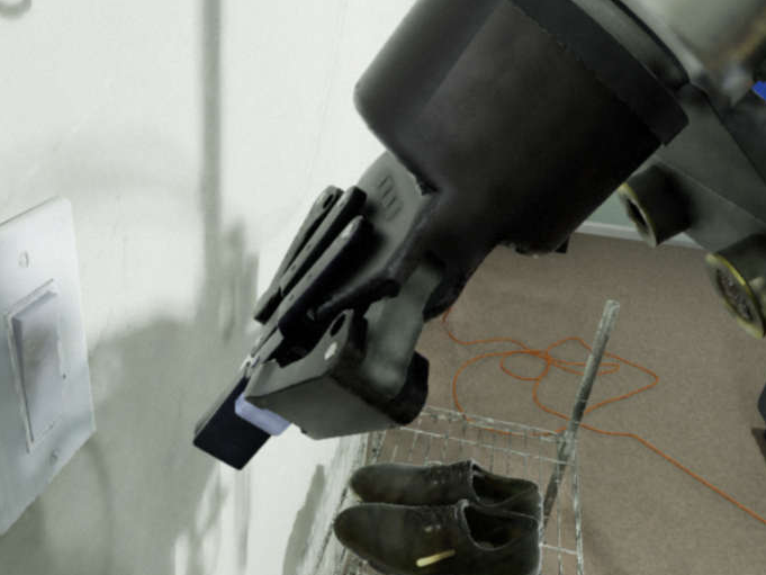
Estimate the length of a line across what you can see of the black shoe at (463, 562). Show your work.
True size ≈ 25.3 cm
Opposite edges: (369, 566), (540, 560)
Apparent size = √((540 - 369)² + (566 - 560)²) = 171 px
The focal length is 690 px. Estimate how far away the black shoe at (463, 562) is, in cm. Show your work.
Distance = focal length × true size / apparent size = 690 × 25.3 / 171 = 102.1 cm
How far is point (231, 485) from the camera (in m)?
0.659
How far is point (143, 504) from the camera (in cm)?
45.1
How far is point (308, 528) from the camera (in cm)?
119.0
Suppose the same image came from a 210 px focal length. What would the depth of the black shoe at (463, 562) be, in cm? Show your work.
Distance = focal length × true size / apparent size = 210 × 25.3 / 171 = 31.1 cm
